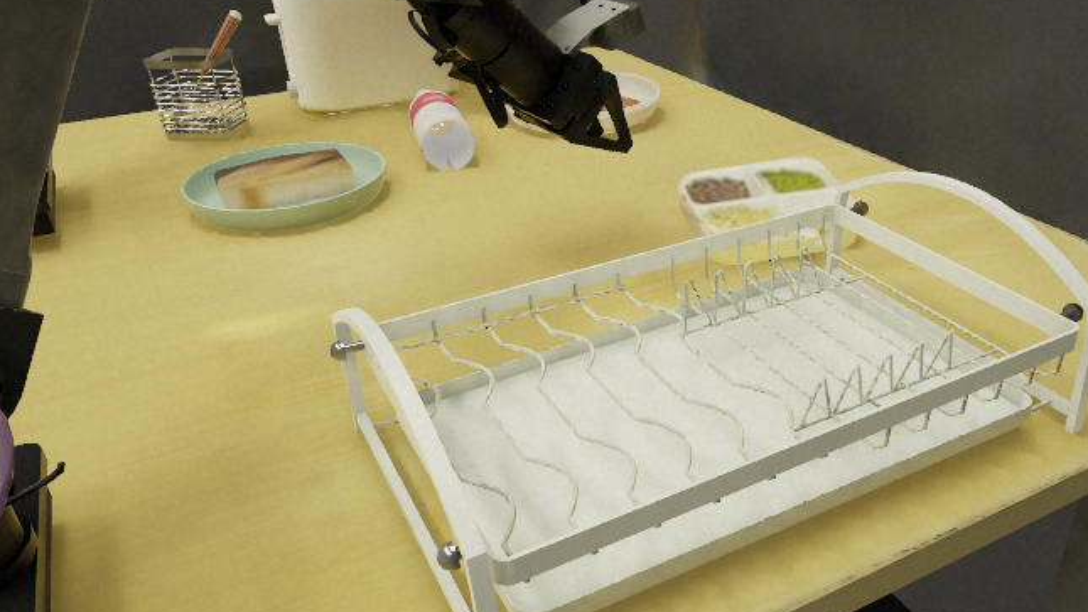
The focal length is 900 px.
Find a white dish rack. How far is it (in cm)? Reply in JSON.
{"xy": [1014, 304], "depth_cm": 59.5}
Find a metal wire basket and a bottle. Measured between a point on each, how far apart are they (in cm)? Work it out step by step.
Metal wire basket: at (188, 130), depth ≈ 116.9 cm
Bottle: at (449, 130), depth ≈ 100.4 cm
Difference across the image ≈ 38.1 cm
Depth difference = 116.9 - 100.4 = 16.5 cm
Total distance = √(difference across the image² + depth difference²) = √(38.1² + 16.5²) = 41.5 cm
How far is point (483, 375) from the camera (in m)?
0.614
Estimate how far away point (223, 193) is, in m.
0.906
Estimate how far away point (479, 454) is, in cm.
55.3
